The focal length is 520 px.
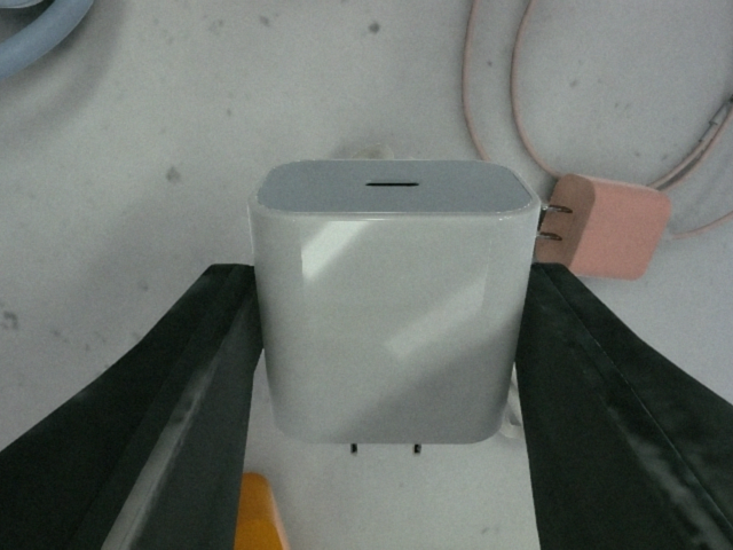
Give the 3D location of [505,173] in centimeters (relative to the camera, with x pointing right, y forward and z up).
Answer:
(2.3, 8.4, 1.7)

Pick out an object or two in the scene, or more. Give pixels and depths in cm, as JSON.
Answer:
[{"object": "pink plug", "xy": [609, 226], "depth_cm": 21.8}, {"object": "white plug charger", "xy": [368, 275], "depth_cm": 7.2}]

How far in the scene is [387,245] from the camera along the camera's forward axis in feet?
0.229

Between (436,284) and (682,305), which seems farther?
(682,305)

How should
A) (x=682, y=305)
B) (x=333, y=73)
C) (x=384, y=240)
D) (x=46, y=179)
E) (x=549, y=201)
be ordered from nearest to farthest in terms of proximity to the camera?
(x=384, y=240), (x=46, y=179), (x=333, y=73), (x=549, y=201), (x=682, y=305)

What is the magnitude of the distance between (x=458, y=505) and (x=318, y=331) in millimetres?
233

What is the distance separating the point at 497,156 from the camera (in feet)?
0.750

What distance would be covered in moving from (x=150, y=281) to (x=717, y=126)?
274mm

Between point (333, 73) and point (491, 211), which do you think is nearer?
point (491, 211)

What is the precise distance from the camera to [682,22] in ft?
0.787

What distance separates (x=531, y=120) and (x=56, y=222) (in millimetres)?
196

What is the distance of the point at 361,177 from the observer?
3.25 inches

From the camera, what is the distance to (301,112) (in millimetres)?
199

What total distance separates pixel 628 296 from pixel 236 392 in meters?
0.252

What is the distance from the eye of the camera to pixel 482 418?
0.085m

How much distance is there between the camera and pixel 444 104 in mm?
215

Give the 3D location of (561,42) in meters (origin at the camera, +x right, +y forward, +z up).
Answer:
(0.085, 0.224, 0.101)

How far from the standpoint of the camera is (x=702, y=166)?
265 mm
